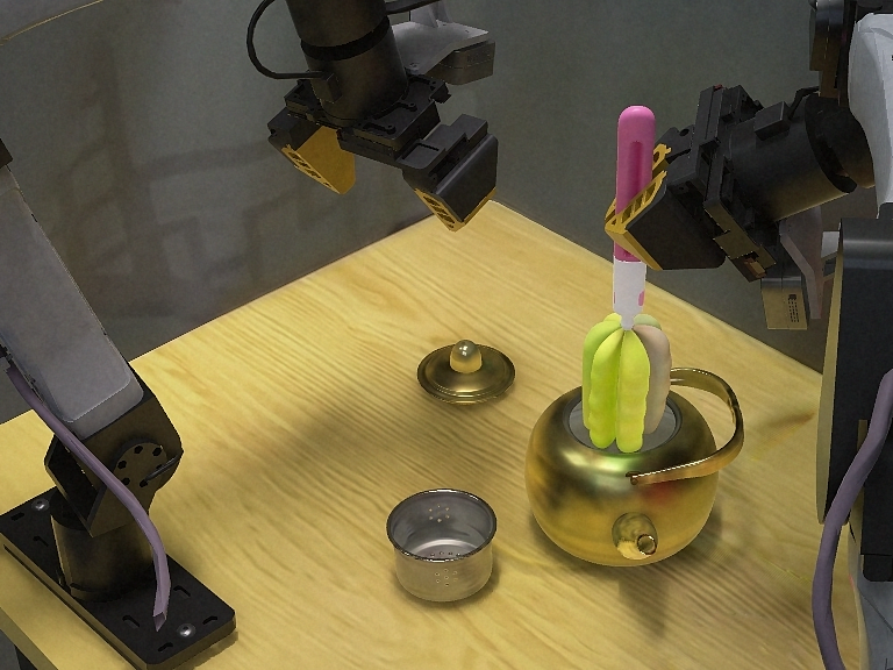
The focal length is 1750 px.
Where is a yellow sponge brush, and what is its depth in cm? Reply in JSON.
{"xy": [633, 378], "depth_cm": 106.7}
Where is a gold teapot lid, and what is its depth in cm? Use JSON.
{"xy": [469, 379], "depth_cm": 134.6}
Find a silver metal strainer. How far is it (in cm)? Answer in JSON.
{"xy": [414, 570], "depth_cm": 114.6}
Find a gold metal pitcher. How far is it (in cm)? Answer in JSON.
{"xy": [652, 497], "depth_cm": 113.4}
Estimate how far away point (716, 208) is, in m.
0.911
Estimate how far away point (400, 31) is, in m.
1.133
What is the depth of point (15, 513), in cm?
122.2
